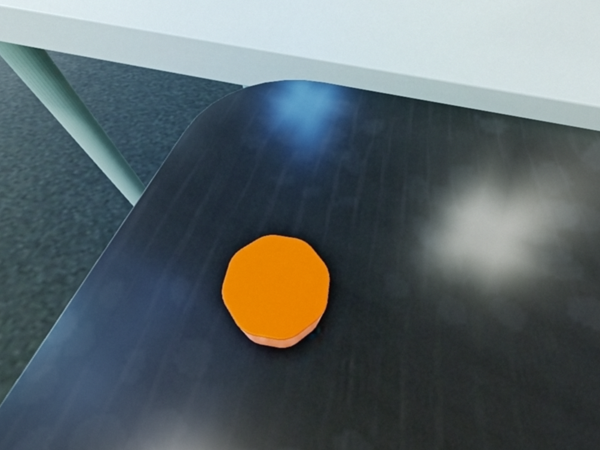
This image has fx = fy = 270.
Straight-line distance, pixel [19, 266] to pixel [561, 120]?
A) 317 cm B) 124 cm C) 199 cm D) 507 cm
B
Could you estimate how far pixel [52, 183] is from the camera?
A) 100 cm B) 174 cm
A
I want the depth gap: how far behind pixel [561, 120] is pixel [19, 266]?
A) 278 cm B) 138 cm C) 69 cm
C
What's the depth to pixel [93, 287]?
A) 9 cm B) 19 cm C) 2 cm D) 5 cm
A
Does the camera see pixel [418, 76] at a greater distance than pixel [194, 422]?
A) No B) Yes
B
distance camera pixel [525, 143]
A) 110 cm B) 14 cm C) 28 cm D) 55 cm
B
